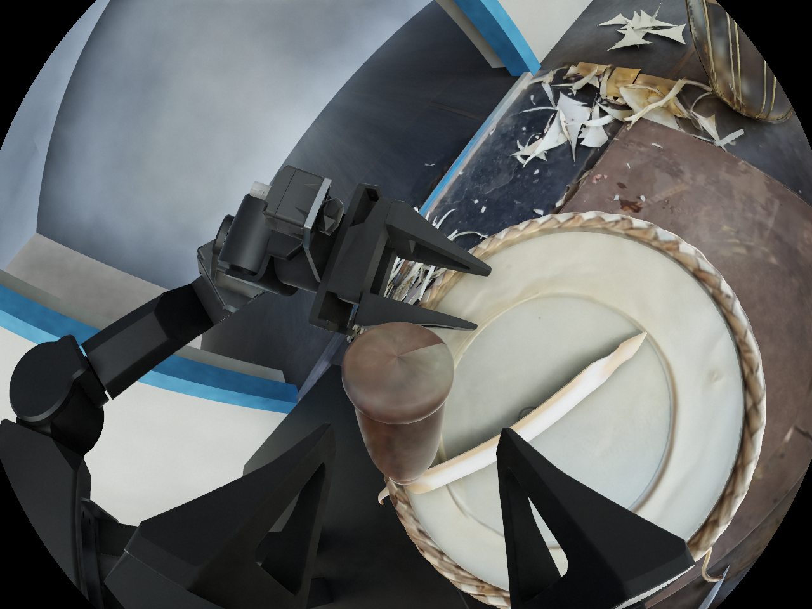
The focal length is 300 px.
Which one is closer to the fingertips here, the spot at 677,262 or the long white strip seen at 528,428? -> long white strip seen at 528,428
Is the tool tip left of the spot at 476,545? Yes or no? -> Yes
How far must I push the gripper forward so the fingertips line up with the spot at 476,545? I need it in centimeters. -> 0.8
Which direction and how far sideways to align the fingertips with the spot at 595,382? I need it in centimeters. Positive means right. -> +9.8
Homework: in the wrist camera image, how far above or below the gripper axis is the spot at 476,545? I need it in centimeters. Positive means up. -> -12.3
